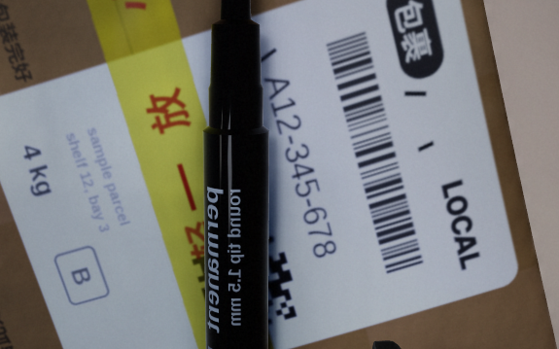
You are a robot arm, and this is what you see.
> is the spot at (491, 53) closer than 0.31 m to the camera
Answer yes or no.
yes
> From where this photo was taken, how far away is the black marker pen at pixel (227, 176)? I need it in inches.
about 5.5 in
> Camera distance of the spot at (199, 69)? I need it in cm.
about 14.8 cm
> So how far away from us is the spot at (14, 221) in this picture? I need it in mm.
about 154 mm
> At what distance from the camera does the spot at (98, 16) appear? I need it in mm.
about 144 mm
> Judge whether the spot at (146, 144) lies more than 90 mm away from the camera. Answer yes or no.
yes
